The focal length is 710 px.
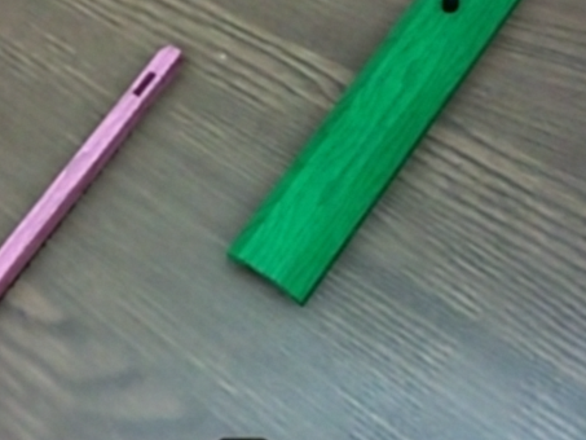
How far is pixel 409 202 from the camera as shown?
0.30 m

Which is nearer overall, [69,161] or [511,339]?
[511,339]

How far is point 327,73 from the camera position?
1.073ft

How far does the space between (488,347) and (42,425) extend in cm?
17.9

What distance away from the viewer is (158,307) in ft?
0.96

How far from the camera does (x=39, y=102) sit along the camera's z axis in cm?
34.6

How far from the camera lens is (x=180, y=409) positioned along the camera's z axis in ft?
0.90

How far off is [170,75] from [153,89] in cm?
1.2

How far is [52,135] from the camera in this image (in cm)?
33.7

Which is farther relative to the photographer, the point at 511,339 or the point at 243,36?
the point at 243,36

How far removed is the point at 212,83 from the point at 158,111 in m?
0.03

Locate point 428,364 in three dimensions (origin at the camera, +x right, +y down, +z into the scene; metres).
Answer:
(0.051, 0.054, 0.270)

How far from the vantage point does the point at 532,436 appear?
255 millimetres

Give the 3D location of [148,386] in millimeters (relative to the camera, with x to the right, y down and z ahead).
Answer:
(-59, 67, 281)

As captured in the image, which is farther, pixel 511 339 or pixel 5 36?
pixel 5 36

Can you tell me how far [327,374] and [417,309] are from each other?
1.68 inches

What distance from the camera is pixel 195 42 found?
1.133ft

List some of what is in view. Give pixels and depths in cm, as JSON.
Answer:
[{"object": "trough", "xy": [314, 236], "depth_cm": 27.8}]
